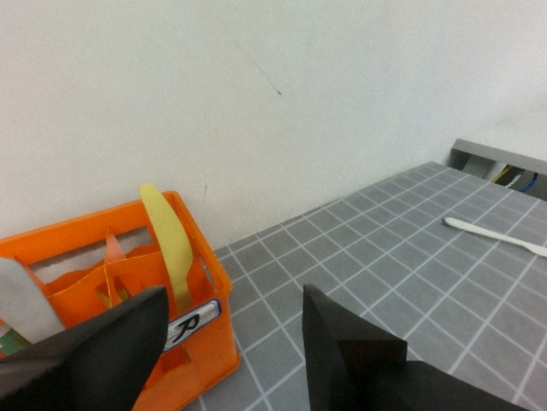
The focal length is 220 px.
What's the distance to the white knife located at (x=490, y=233) from the camera position? In mm, please.

364 mm

depth of the yellow knife located at (x=178, y=248)
In mm, please.

165 mm

Next: depth of the surface at (x=516, y=196) minus depth of the grey fork located at (x=0, y=283). In mm, please.

356 mm

Give me the range from the camera to the surface at (x=3, y=341). In mm, please.

129 mm

